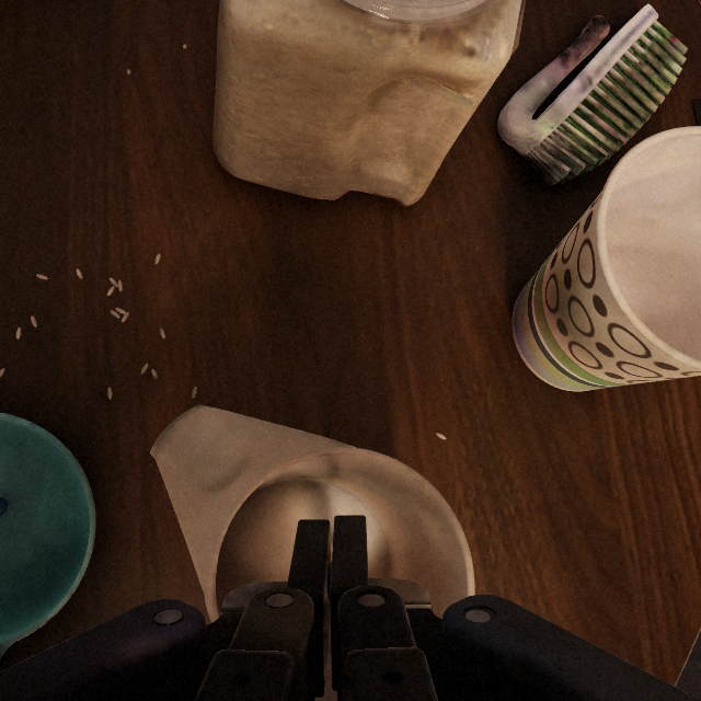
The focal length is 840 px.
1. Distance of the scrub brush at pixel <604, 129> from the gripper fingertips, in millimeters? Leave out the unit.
291
